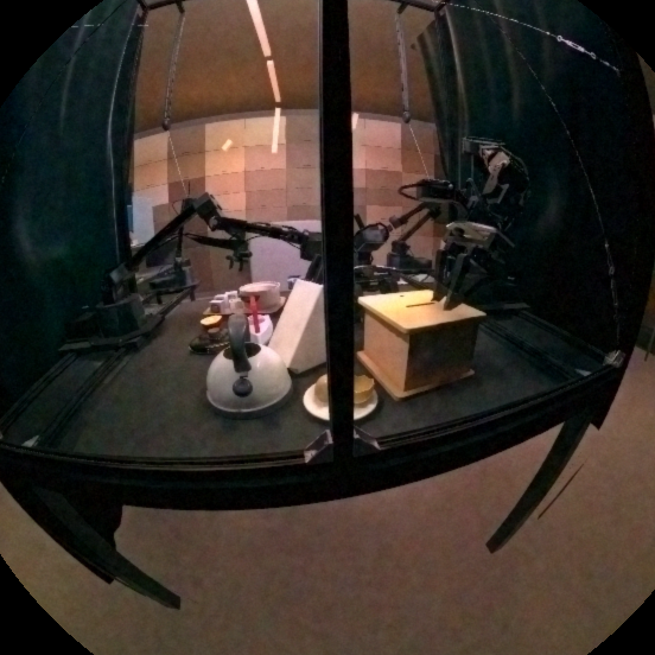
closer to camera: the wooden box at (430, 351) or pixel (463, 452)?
Looks like pixel (463, 452).
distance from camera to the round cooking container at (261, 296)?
It's about 721 mm away.
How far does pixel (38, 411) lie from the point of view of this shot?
About 306 mm.
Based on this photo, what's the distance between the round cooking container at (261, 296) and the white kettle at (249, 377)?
It's about 416 mm.
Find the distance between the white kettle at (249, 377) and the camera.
Maybe 338 mm.
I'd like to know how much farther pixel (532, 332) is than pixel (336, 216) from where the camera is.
Pixel (532, 332) is farther by 380 mm.
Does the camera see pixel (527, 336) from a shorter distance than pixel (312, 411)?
no
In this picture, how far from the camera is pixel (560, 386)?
About 324 mm.
